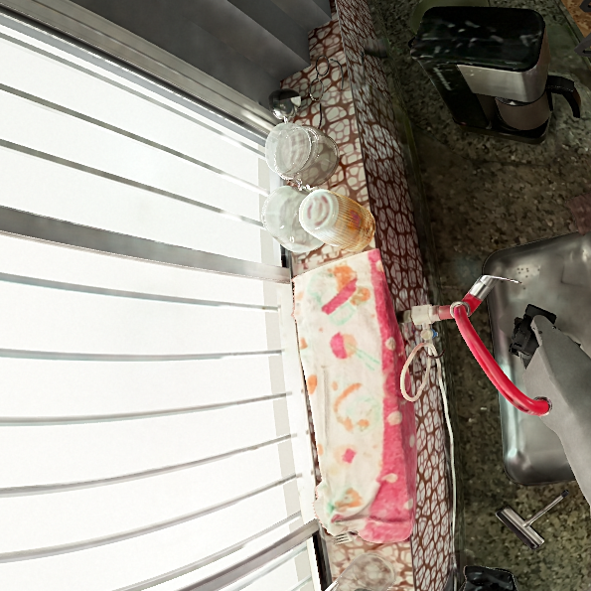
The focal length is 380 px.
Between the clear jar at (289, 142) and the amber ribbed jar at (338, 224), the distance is 19 cm.
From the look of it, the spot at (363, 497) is 61 cm from the camera.
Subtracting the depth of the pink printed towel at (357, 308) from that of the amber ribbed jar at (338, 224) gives -9 cm.
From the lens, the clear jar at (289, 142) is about 62 cm away.
